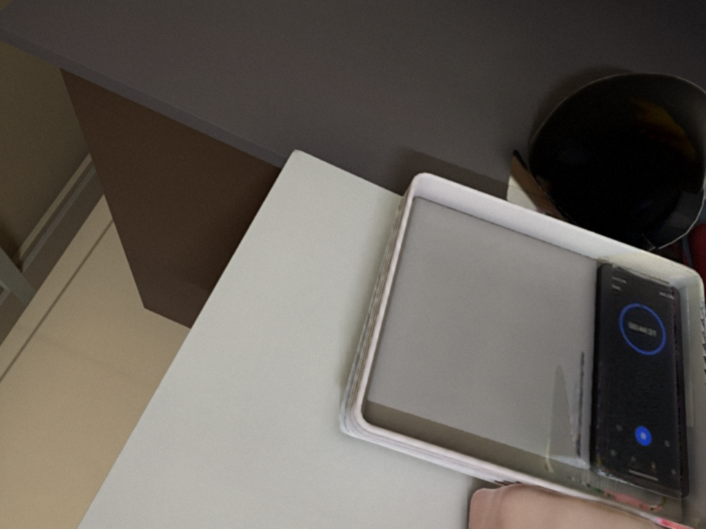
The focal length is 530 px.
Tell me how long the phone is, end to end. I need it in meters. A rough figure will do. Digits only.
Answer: 0.18
